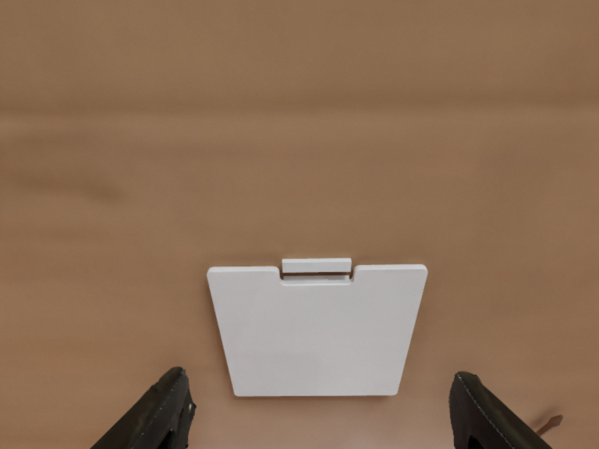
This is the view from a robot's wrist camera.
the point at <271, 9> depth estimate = 6 cm
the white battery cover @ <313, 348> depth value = 11 cm
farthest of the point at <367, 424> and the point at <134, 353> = the point at <367, 424>
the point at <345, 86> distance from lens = 6 cm
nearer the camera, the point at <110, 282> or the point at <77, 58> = the point at <77, 58>
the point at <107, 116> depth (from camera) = 7 cm
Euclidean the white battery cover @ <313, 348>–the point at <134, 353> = 6 cm
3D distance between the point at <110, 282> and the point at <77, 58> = 6 cm
